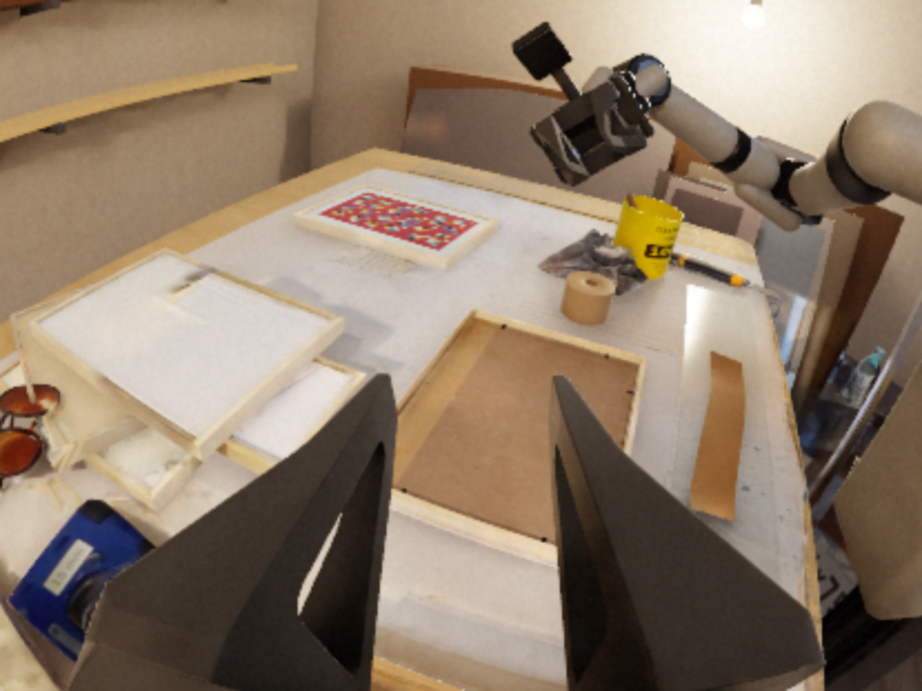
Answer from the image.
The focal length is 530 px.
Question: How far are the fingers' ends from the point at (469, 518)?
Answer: 312 mm

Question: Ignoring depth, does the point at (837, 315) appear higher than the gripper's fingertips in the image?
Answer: yes

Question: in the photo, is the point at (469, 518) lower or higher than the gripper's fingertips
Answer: lower

